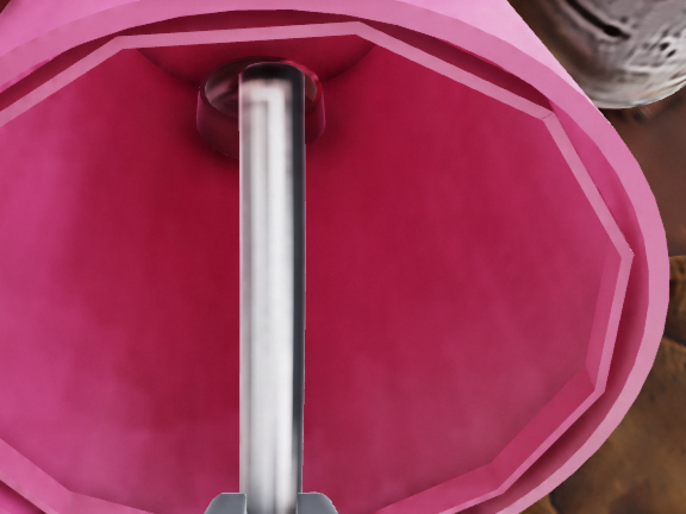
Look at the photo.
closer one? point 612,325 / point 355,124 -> point 612,325
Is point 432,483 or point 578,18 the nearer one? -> point 432,483
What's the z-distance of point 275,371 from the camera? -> ~10.9 cm
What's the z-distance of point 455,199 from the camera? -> ~19.0 cm
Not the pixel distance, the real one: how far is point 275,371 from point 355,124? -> ~12.9 cm
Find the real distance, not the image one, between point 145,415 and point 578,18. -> ~17.0 cm
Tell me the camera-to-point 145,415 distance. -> ~17.4 cm
